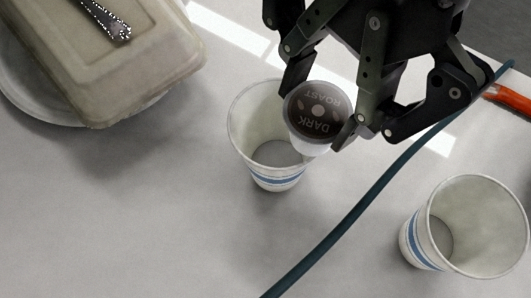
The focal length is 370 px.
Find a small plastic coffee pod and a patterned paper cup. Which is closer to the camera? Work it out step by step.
Small plastic coffee pod: pixel (315, 135), depth: about 25.2 cm
Patterned paper cup: pixel (490, 238), depth: about 34.6 cm
Compare the depths: 25.2 < 34.6
Answer: small plastic coffee pod
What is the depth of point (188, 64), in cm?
39.1
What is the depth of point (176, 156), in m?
0.421
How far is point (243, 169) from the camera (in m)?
0.422
